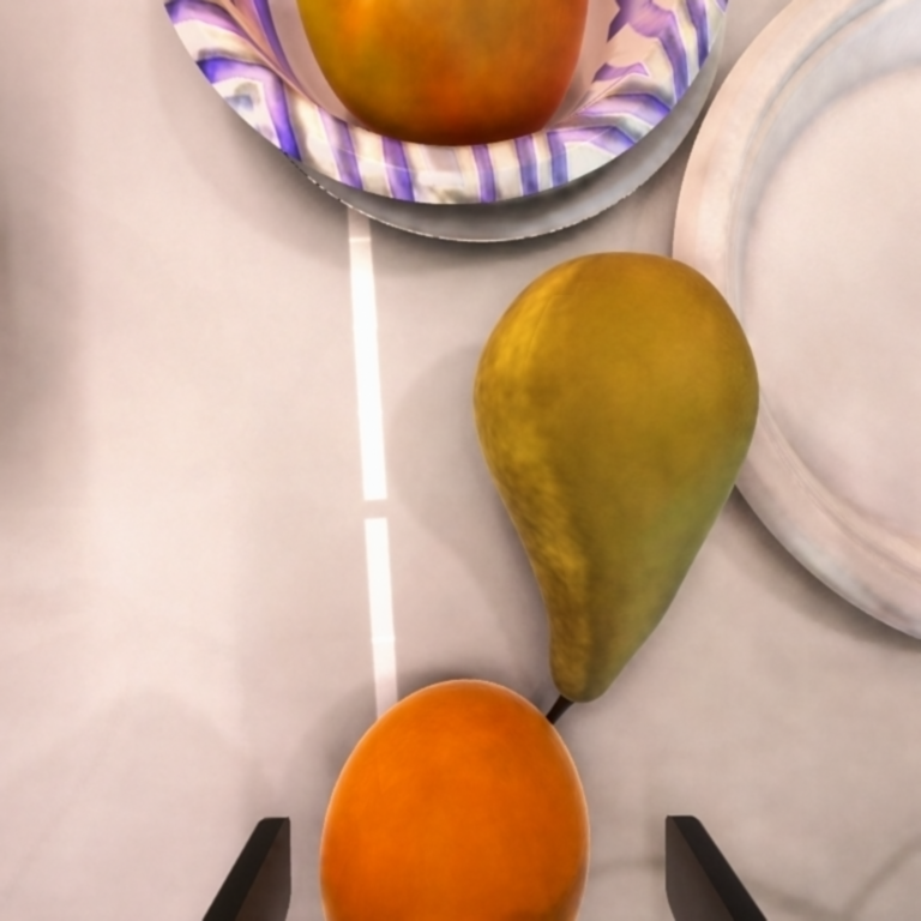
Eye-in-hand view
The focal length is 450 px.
Do you know how far the fingertips are from the surface at [187, 311]? In m, please. A rough figure will do.
0.17 m
how far ahead of the gripper tips is the surface at [736, 666] along its axis
In m, please. A rough figure will do.
0.03 m
What distance along the pointing axis separates the jaws from the surface at [794, 228]? In m, please. A rough figure will do.
0.03 m
To get my fingers lined up with the surface at [736, 666], which way and how far do I move sideways? In m, please. A rough figure will do.
0.08 m right
Checking alignment with the surface at [794, 228]: does the arm go left or right?
right
